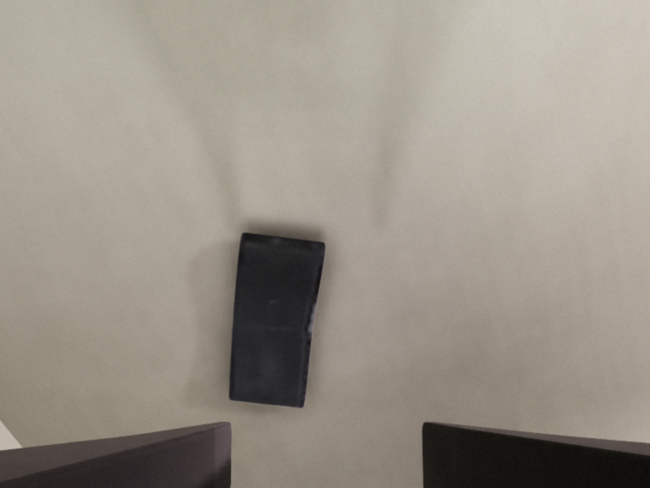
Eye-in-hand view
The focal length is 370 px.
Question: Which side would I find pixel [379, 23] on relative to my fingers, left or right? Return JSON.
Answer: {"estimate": "right"}

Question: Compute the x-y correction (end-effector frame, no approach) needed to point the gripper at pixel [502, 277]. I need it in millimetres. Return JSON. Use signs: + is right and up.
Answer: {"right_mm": 58, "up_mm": 34}

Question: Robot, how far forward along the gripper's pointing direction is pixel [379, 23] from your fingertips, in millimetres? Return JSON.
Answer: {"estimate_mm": 14}

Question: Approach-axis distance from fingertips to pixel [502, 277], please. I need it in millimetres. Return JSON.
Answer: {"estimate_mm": 37}

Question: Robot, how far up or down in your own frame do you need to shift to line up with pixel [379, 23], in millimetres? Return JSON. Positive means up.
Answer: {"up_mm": 101}

